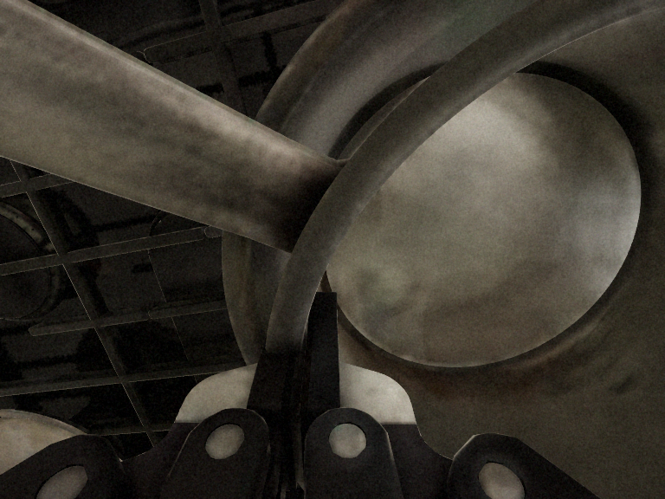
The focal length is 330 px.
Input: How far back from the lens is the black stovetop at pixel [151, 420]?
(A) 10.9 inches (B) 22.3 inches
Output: (A)
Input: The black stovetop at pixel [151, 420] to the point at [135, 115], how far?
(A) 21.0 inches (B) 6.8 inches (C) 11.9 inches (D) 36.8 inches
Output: (C)
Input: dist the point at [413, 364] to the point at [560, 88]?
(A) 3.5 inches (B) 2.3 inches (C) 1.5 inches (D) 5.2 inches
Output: (D)
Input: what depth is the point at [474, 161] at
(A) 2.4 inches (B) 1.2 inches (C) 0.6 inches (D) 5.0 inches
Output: (D)
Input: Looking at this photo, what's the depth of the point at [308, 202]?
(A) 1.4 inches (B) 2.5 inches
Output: (B)
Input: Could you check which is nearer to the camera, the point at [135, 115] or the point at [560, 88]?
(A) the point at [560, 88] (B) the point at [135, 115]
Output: (B)
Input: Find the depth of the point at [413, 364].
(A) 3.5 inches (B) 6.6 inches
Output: (B)
